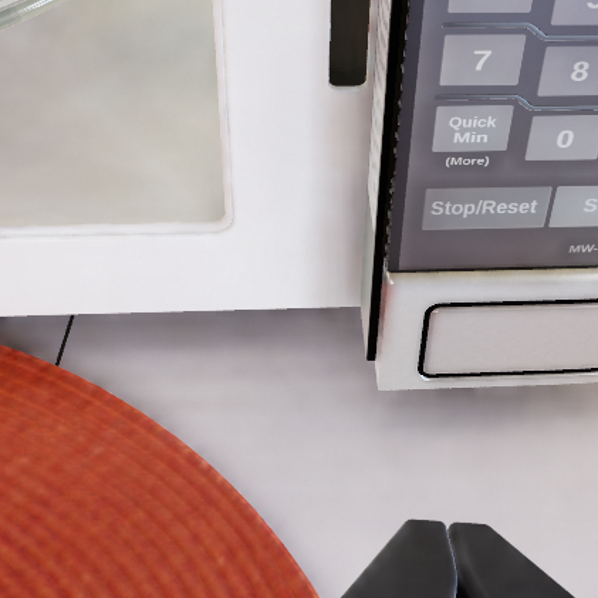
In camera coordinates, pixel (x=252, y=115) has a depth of 9.6 in.
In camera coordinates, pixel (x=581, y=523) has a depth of 10.8 in.
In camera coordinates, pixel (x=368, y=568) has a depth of 3.5 in.
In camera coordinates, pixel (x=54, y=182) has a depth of 11.3 in.
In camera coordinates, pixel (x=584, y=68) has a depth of 8.0 in.
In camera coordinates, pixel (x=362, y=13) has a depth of 9.0 in.
